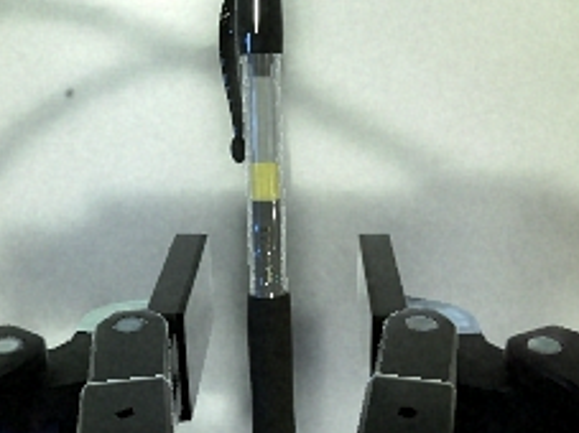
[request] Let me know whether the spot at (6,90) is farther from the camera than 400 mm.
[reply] nope
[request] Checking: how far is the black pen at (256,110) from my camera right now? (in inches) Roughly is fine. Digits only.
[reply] 8
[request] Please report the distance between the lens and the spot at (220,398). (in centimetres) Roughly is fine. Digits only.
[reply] 22
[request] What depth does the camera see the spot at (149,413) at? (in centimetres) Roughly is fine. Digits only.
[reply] 10
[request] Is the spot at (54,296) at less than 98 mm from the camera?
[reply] nope
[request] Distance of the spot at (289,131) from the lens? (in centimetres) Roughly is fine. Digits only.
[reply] 21
